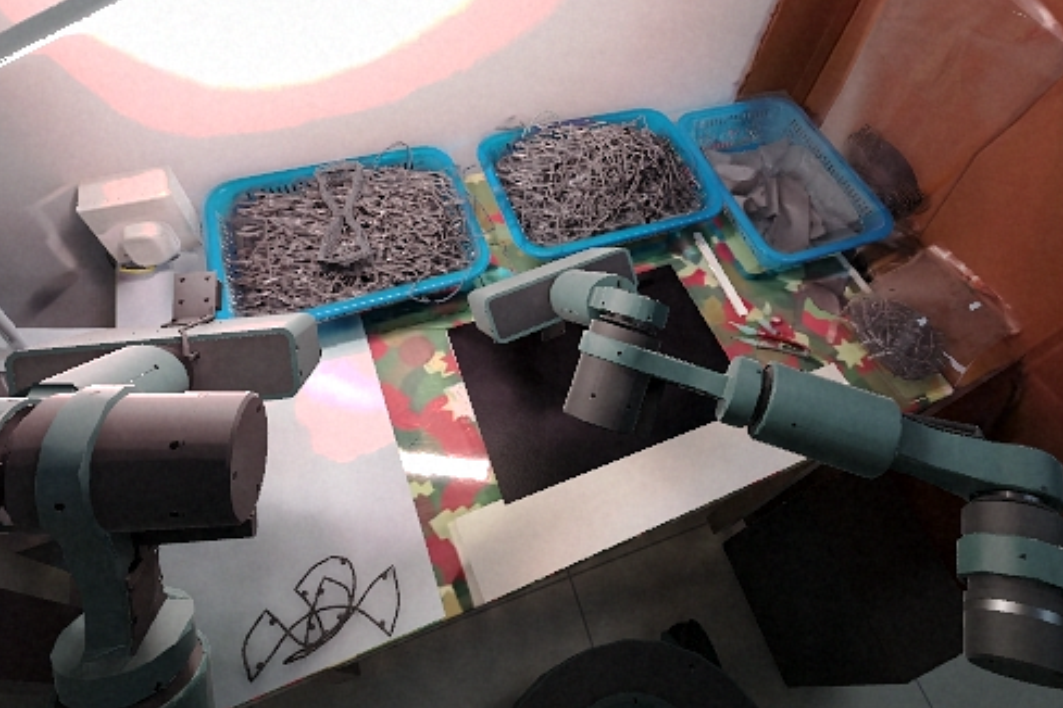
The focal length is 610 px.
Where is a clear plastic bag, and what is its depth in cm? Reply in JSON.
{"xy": [942, 38], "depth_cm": 71.7}
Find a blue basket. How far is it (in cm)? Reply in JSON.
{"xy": [879, 216], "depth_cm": 81.9}
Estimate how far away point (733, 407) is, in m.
0.422
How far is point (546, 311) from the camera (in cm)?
57.2
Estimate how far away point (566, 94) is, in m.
0.800
